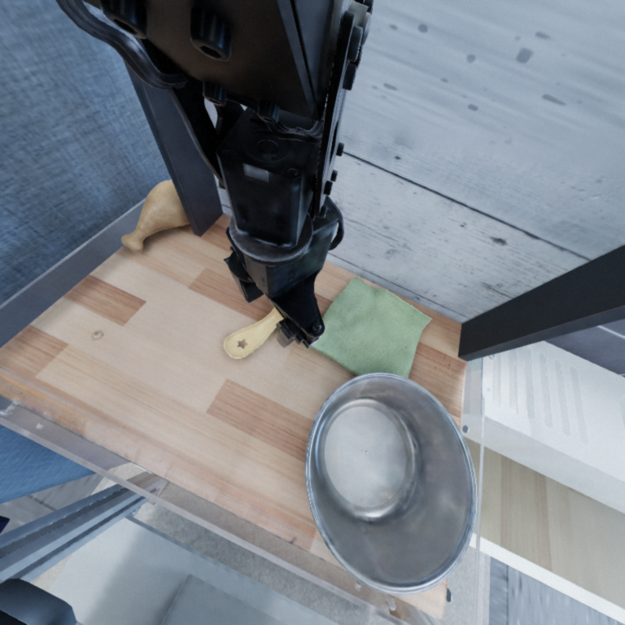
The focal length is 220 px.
Input: distance from camera to the yellow brush at <261, 333>? No need to be exact.
Output: Approximately 0.21 m.
Input: How much distance separates the camera from the surface at <45, 506>? No need to be exact.
Output: Depth: 0.49 m.
Input: What's the range from the camera to the metal bowl at <417, 488>? No need to be exact.
Output: About 0.17 m from the camera.
Input: please estimate depth for the white cupboard at <523, 566>
No need to be exact.
Output: Estimated at 0.23 m.
Input: distance from the yellow brush at <261, 333> to the white cupboard at <523, 566>? No need to be exact.
Output: I'd say 0.37 m.
Input: The metal bowl at <417, 488> is how far from the chicken drumstick at <155, 210>? No need to be exact.
Output: Looks like 0.35 m.
Input: Identify the one closer to the camera: the surface at <487, 543> or the surface at <390, 452>.
Output: Closer: the surface at <390, 452>
Input: What's the front-to-back distance from the surface at <223, 407> to the chicken drumstick at <155, 210>, relative to the camera? No need to be exact.
Output: By about 0.04 m.
